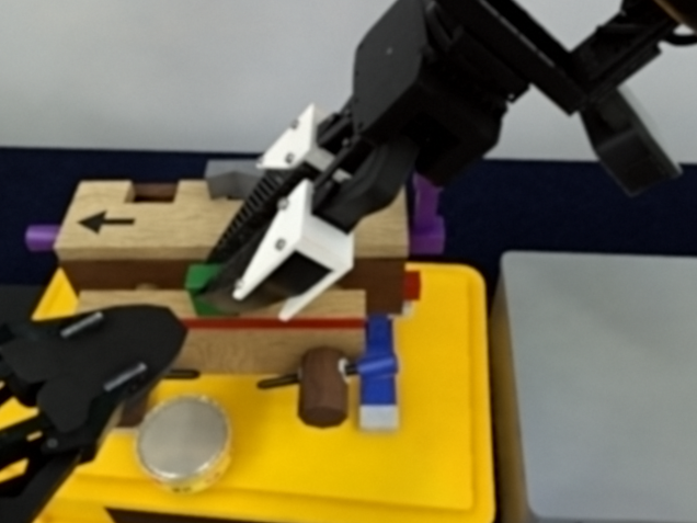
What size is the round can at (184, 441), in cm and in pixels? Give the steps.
Real size ≈ 8.0 cm
Opposite edges: (158, 404), (214, 482)
Apparent size = sqrt((214 - 158)^2 + (482 - 404)^2) = 96 px
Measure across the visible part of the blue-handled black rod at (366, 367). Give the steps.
Real size ≈ 4.0 cm
Opposite edges: (344, 371), (399, 362)
Apparent size = sqrt((399 - 344)^2 + (371 - 362)^2) = 56 px
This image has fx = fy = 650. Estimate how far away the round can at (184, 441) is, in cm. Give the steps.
Depth = focal length * real size / apparent size = 650 * 8.0 / 96 = 54.2 cm
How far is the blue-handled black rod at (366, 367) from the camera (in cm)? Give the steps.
Depth = focal length * real size / apparent size = 650 * 4.0 / 56 = 46.4 cm
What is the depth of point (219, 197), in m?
0.510
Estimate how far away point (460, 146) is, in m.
0.295
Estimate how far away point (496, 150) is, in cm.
103.9
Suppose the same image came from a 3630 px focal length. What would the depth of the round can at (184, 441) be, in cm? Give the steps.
Depth = focal length * real size / apparent size = 3630 * 8.0 / 96 = 302.5 cm
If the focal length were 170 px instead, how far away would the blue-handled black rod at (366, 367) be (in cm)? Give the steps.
Depth = focal length * real size / apparent size = 170 * 4.0 / 56 = 12.1 cm
